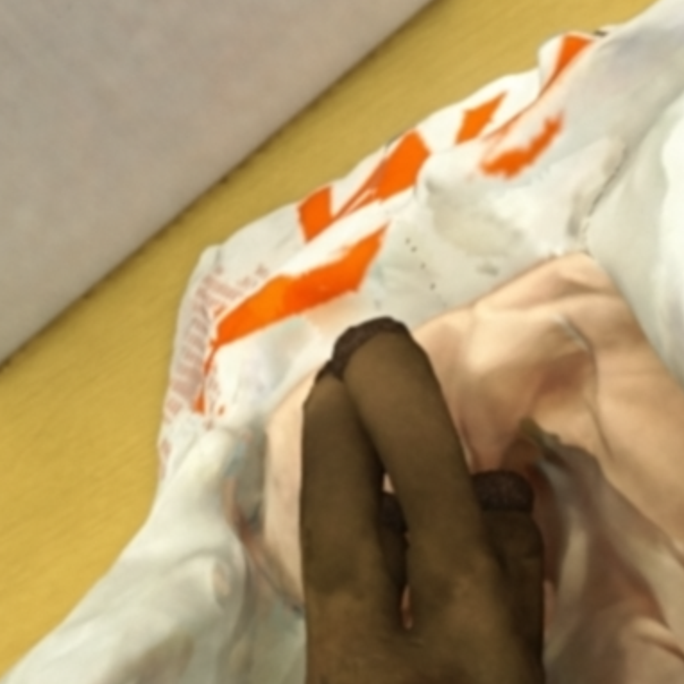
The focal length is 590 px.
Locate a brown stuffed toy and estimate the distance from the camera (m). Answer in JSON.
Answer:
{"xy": [466, 584], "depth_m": 0.124}

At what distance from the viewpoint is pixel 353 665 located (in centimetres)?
11.6

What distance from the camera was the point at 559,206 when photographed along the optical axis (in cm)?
17.8

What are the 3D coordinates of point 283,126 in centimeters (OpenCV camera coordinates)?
(-2.9, -11.5, 34.4)

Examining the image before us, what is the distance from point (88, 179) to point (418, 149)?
0.16 m

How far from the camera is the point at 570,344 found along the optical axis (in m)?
0.19

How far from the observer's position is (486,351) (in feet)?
0.58

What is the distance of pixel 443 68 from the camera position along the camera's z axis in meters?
0.32

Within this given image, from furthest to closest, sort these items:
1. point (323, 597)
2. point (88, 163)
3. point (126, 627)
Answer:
point (88, 163), point (126, 627), point (323, 597)

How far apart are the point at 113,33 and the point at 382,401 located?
8.09 inches

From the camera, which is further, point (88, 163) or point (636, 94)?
point (88, 163)

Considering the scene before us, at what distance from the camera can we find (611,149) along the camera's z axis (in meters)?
0.17

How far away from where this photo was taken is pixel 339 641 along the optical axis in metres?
0.12

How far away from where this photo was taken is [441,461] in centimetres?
13.8

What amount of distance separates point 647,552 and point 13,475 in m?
0.31

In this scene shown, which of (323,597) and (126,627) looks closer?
(323,597)

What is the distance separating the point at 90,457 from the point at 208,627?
17.1 centimetres

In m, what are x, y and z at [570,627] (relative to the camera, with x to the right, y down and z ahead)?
(0.071, 0.089, 0.167)
